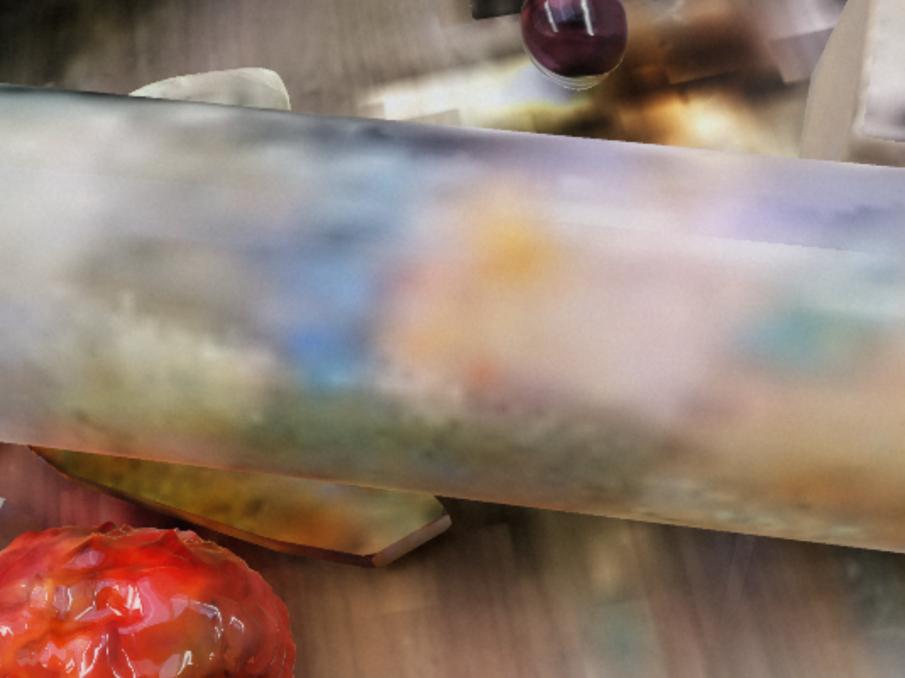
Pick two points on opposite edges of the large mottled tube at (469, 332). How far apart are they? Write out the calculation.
True span ≈ 11.3 cm
Opposite edges: (454, 496), (489, 128)
Span in pixels = √((489 − 454)² + (496 − 128)²) = 370 px
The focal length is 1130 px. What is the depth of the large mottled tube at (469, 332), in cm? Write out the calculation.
Distance = focal length × true span ÷ span in pixels = 1130 × 11.3 ÷ 370 = 34.5 cm
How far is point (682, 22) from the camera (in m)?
0.526
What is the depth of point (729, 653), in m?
0.399
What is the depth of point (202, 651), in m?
0.364
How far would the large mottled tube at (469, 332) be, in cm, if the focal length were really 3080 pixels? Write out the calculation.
Distance = focal length × true span ÷ span in pixels = 3080 × 11.3 ÷ 370 = 94.1 cm
